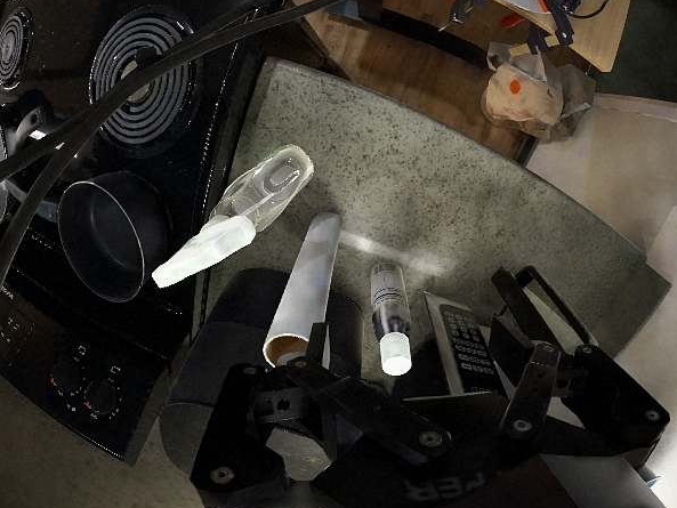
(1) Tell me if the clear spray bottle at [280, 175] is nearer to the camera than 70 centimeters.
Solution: Yes.
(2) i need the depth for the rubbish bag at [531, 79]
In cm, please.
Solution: Estimated at 74.2 centimeters.
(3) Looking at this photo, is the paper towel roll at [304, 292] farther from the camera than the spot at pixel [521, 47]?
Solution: No.
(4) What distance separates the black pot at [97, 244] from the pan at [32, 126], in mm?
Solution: Around 241 millimeters.
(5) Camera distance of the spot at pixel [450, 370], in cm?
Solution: The depth is 35.4 centimeters.
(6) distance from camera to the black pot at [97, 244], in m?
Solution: 0.452 meters from the camera.
